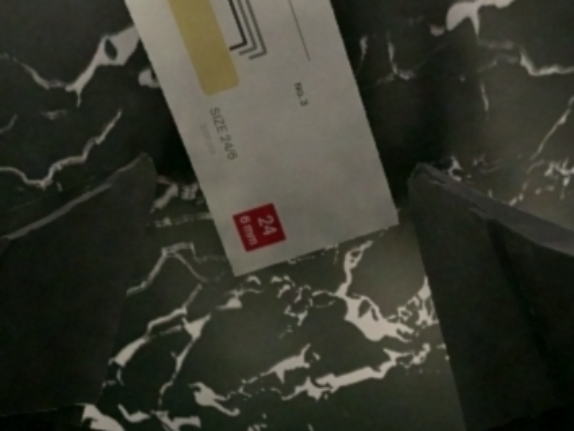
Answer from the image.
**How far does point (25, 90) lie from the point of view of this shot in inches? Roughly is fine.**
approx. 6 in

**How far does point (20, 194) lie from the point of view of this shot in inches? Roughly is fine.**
approx. 7 in

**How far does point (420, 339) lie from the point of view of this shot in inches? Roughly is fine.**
approx. 7 in

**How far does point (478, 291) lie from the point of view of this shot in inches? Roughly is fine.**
approx. 4 in

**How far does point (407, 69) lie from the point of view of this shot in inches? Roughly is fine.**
approx. 6 in

